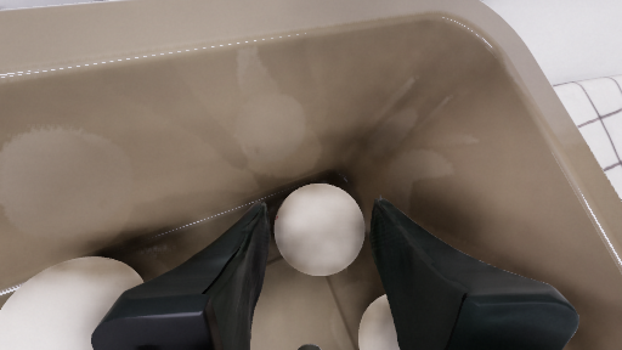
Prompt: Nearer to camera: pixel (314, 226), or pixel (211, 260)?
(A) pixel (211, 260)
(B) pixel (314, 226)
Response: A

Prompt: Would pixel (452, 261) be more than 100 millimeters from the camera in this shot?
(A) No
(B) Yes
Response: A

Prompt: Which one is more distant from the lens: pixel (383, 182) or pixel (538, 80)?
(A) pixel (538, 80)
(B) pixel (383, 182)
Response: B

Prompt: Please report the distance between the lens and pixel (94, 265).
(A) 177 millimeters
(B) 64 millimeters
(C) 126 millimeters
(D) 90 millimeters
Response: D

Prompt: How far is pixel (476, 65) to pixel (538, 80)?
Response: 18 millimeters

